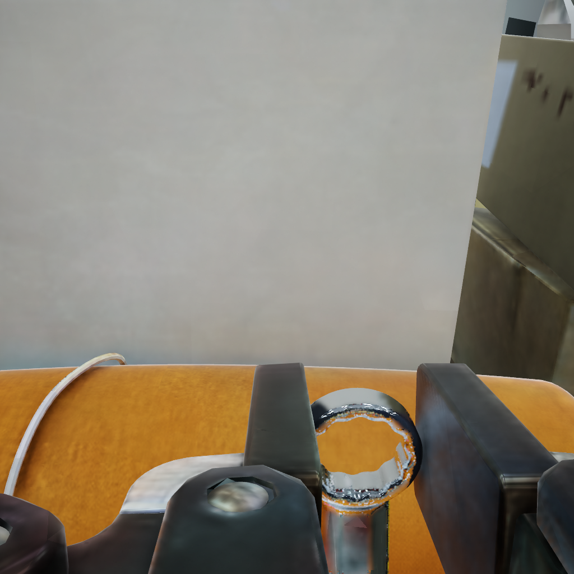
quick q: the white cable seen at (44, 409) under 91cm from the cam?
Yep
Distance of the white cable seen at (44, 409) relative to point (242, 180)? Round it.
About 22cm
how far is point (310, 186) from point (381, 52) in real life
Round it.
About 11cm
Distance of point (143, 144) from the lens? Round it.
About 47cm
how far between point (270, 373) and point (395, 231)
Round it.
About 43cm
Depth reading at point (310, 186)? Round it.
About 49cm
